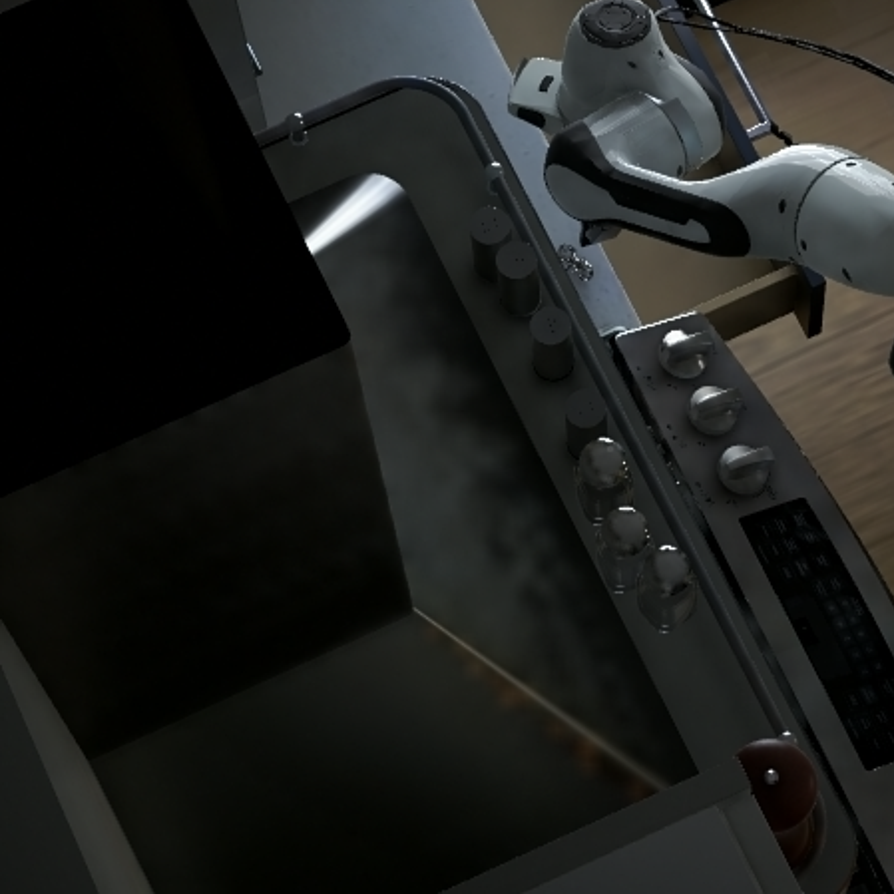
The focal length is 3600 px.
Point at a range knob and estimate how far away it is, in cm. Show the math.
Location: (673, 355)
Edges: (659, 354), (708, 354)
Size in pixels = 708 - 659 = 49 px
Actual size ≈ 5.3 cm
Distance = focal length × actual size / size in pixels = 3600 × 5.3 / 49 = 389.4 cm
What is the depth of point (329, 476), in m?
2.151
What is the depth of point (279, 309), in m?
2.453
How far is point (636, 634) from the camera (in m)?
2.778
